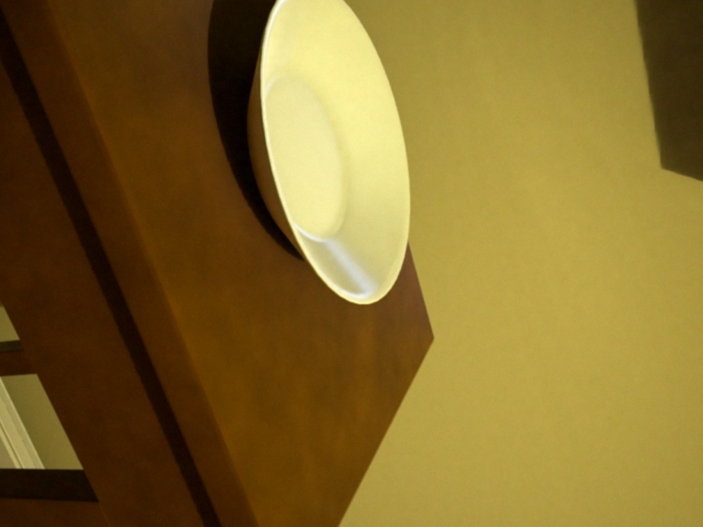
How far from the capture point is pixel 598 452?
24.40 inches

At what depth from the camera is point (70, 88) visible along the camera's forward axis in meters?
0.257

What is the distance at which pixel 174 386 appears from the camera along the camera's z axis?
303 mm

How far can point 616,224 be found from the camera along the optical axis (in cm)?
53.5

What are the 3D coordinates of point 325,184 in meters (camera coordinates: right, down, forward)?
(-0.016, -0.047, 0.409)

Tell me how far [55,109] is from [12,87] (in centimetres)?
4.6

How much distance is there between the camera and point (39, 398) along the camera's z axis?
88.8cm

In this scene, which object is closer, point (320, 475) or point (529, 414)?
point (320, 475)

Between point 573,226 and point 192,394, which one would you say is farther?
point 573,226

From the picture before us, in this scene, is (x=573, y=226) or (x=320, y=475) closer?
(x=320, y=475)

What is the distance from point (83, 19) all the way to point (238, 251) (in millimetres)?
123

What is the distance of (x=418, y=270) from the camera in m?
0.615

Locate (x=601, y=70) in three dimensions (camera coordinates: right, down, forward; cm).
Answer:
(18.3, -14.1, 49.7)

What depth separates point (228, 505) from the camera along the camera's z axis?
0.322 m

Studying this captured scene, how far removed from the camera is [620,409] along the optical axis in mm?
595

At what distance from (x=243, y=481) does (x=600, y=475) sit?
0.430m

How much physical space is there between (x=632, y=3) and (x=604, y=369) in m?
0.296

